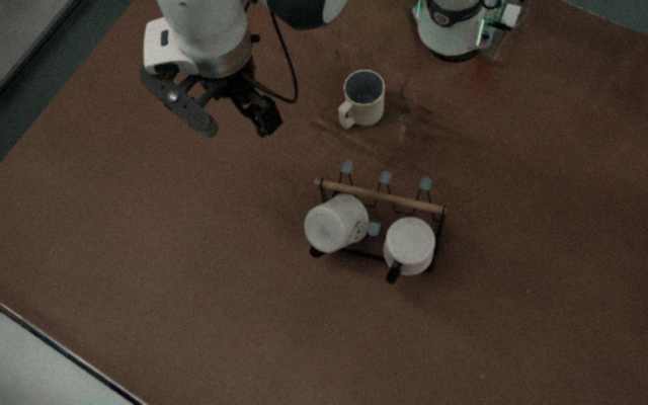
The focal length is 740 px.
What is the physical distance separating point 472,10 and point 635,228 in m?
0.536

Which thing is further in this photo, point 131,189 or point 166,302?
point 131,189

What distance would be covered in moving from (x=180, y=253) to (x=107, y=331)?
20.6cm

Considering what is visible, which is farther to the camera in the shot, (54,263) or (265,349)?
(54,263)

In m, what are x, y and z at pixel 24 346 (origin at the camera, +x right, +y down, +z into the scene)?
(-0.593, 0.286, 1.474)

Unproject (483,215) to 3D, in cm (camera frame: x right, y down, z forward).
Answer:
(31.8, 2.5, 148.5)

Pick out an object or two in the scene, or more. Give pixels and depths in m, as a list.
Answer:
- black rack [425,181]: 1.357 m
- white cup [415,236]: 1.322 m

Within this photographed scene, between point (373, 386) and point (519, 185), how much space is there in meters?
0.498

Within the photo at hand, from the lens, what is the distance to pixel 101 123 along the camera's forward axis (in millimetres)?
1637

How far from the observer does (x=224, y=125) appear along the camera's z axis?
161.0 cm

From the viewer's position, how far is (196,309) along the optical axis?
1.462 m

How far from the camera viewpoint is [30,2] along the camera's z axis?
2545mm

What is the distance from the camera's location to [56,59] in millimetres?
2614

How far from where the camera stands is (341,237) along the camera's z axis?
52.74 inches

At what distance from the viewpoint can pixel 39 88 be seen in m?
2.574

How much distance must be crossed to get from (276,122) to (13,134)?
181.5 centimetres

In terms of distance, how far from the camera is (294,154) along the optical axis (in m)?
1.570
